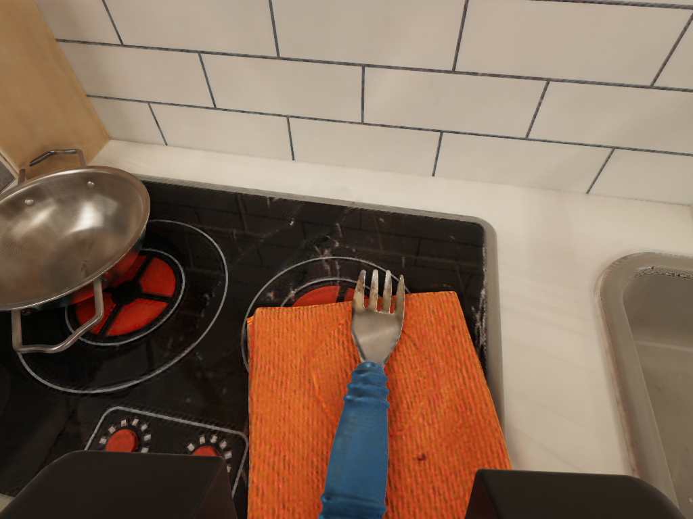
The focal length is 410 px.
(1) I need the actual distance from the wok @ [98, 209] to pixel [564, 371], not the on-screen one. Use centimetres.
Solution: 27.5 centimetres.
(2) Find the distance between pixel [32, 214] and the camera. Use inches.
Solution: 9.4 inches.
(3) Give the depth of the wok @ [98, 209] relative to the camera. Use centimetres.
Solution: 24.9 centimetres.
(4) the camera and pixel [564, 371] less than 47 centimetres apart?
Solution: Yes.
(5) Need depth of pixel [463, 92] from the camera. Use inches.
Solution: 9.0 inches.
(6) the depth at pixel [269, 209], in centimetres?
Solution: 25.6 centimetres.
